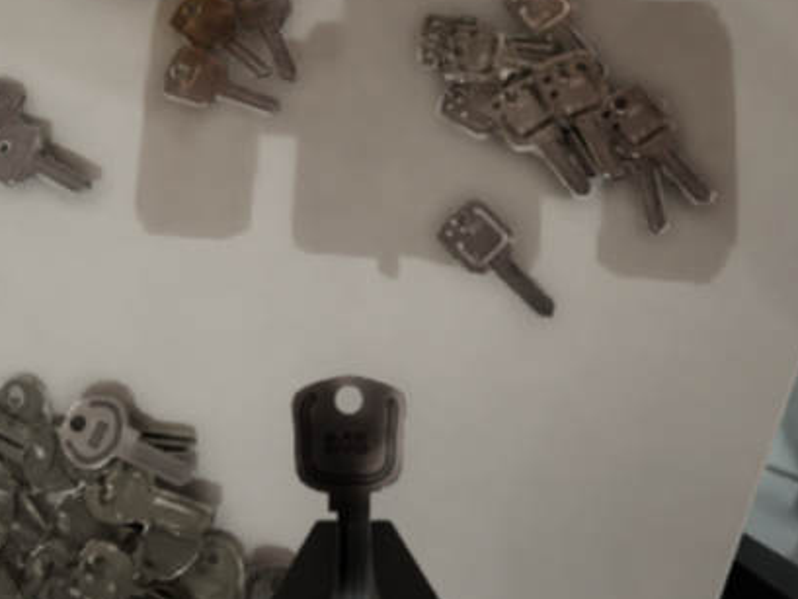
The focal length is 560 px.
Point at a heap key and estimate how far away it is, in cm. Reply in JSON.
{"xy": [30, 414], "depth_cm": 19.2}
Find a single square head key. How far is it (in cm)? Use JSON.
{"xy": [463, 242], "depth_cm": 18.6}
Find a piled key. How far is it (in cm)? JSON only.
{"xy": [512, 123], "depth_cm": 18.9}
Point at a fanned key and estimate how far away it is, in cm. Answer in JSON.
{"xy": [215, 20], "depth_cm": 21.1}
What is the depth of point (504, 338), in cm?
18.1
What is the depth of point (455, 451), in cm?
17.7
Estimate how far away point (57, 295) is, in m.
0.20
